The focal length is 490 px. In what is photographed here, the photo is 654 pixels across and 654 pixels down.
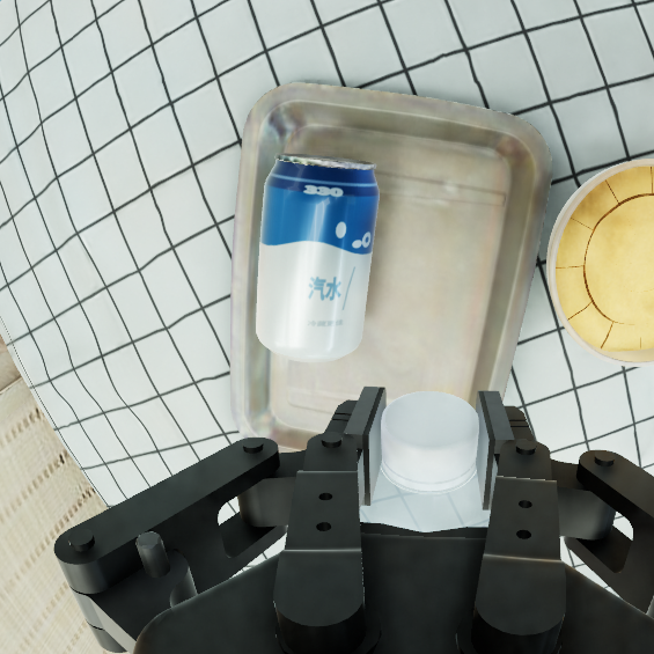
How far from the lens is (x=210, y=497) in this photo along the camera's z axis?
0.312ft

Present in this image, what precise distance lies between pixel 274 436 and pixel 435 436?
0.23 metres

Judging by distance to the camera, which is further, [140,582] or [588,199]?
[588,199]

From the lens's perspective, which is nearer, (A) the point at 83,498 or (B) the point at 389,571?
(B) the point at 389,571

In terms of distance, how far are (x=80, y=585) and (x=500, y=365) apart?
26.8 centimetres

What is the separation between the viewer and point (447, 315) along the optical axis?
0.982 feet

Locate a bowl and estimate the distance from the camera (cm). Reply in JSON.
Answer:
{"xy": [565, 215], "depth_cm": 21.4}

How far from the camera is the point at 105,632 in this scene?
0.247 ft

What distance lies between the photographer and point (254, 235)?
299mm

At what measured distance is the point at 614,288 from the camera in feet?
0.76

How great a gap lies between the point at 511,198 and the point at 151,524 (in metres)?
0.25

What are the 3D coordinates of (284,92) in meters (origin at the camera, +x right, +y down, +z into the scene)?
(-0.030, -0.135, 0.262)

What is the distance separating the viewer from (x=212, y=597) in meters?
0.07

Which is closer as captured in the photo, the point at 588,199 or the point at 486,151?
the point at 588,199

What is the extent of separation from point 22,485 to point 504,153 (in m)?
0.54

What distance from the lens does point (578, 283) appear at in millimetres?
231

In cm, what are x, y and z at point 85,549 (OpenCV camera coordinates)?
(-4.5, 3.9, 7.5)

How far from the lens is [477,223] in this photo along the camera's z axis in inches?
10.83
